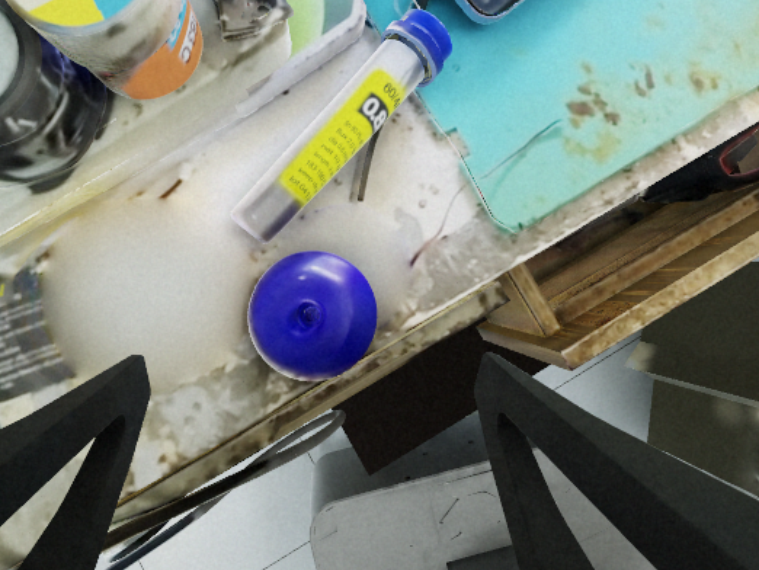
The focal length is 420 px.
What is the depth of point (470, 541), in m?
0.631
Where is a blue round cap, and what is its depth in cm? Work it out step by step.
Location: (332, 298)
Opposite edges: (266, 361), (358, 269)
Apparent span = sqrt((358 - 266)**2 + (361 - 269)**2) = 130 px
Real span ~ 4.8 cm
Depth = focal length * real span / apparent span = 420 * 4.8 / 130 = 15.5 cm
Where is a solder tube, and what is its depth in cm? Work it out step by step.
Location: (272, 192)
Opposite edges: (243, 226), (414, 52)
Apparent span = sqrt((414 - 243)**2 + (226 - 52)**2) = 244 px
Real span ~ 8.6 cm
Depth = focal length * real span / apparent span = 420 * 8.6 / 244 = 14.8 cm
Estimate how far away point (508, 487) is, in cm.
9.5
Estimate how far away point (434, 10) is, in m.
0.175
